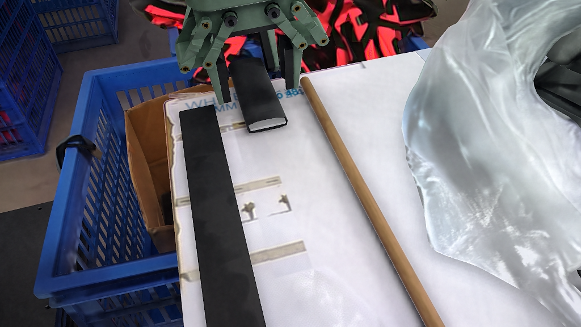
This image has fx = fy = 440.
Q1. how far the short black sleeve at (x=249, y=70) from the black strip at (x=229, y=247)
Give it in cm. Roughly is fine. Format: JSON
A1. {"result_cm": 23}

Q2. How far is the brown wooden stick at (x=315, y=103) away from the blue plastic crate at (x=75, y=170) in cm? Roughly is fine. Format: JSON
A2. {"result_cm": 58}

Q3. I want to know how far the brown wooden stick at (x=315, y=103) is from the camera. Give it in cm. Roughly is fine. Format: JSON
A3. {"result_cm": 44}

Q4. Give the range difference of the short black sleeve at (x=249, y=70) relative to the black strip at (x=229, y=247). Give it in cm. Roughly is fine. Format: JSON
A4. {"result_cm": 16}

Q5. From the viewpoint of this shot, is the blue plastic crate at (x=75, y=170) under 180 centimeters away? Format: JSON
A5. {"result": true}

